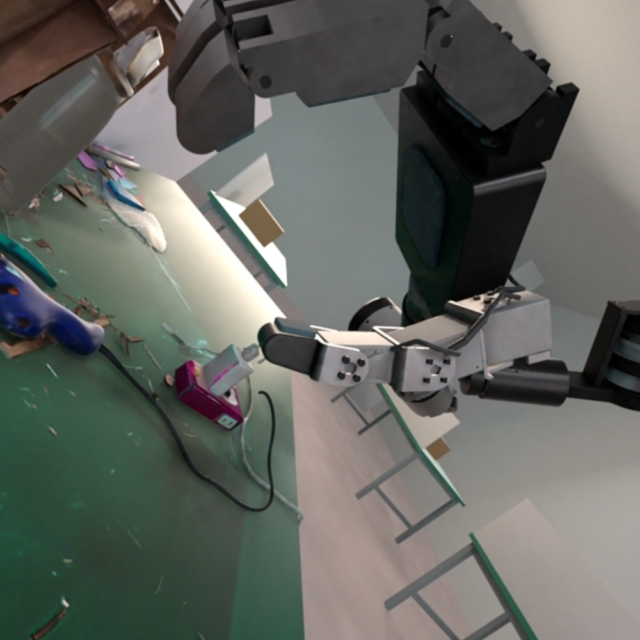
From the lens, the white charger plug at 239,366 is about 0.492 m away.
Measured from the camera, the teal pliers at 24,254 are 0.384 m away.
The range from the camera to the point at 193,620 is 0.293 m.
The range from the camera to the blue glue gun at 20,312 is 0.301 m.
The depth of the point at 222,328 minus the depth of the magenta power strip at 210,406 comes out to 0.318 m.
The straight-line distance between the teal pliers at 24,254 and the magenta power strip at 210,406 is 0.253 m.
From the lens, the point at 134,9 is about 0.348 m away.
The camera is separated from the point at 475,82 by 0.141 m.
